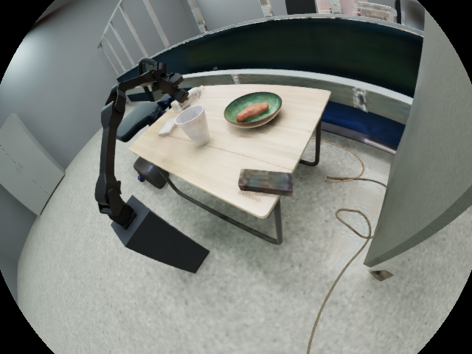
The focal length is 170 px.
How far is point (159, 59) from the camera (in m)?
1.65
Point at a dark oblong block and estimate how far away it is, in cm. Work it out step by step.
Position in the image: (263, 182)
Edge pixels: (238, 179), (291, 184)
Span in the image = √((291 - 238)² + (184 - 179)²) = 53 px
Real span ≈ 12.3 cm
Distance from the camera = focal length · real span / span in the image = 170 · 12.3 / 53 = 39.5 cm
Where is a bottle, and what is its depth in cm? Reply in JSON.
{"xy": [195, 92], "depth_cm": 83.9}
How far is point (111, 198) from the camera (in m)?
0.39
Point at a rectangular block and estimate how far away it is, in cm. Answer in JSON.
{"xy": [169, 124], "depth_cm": 73.4}
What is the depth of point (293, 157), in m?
0.44
